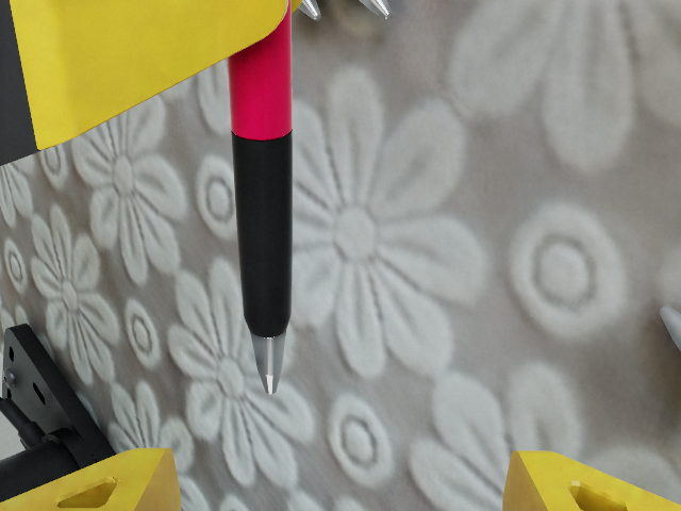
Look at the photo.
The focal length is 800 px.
From the camera, how far is the surface at [60, 417]?
419 mm

Is the distance from the camera to the surface at [657, 393] greater than the distance to the surface at [134, 18]?
yes

i need the depth for the surface at [451, 338]
216 mm

Can you tell how far the surface at [621, 71] is from the camera?
164 mm

Distance, the surface at [657, 393] to the surface at [60, 417]?
330 mm

distance from camera to the surface at [249, 62]?
122 mm

the camera and the surface at [516, 461] more than 200 mm apart?
no

